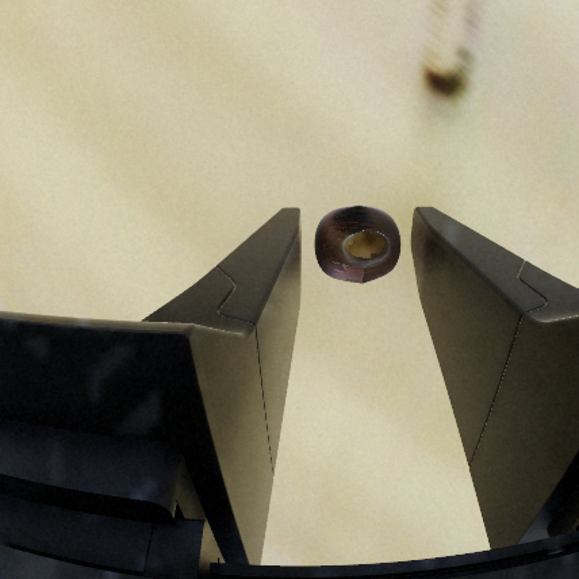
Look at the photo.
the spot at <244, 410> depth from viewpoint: 2.4 inches
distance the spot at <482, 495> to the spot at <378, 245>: 1.9 inches
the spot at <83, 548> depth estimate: 1.7 inches
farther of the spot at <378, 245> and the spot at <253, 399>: The spot at <378, 245>
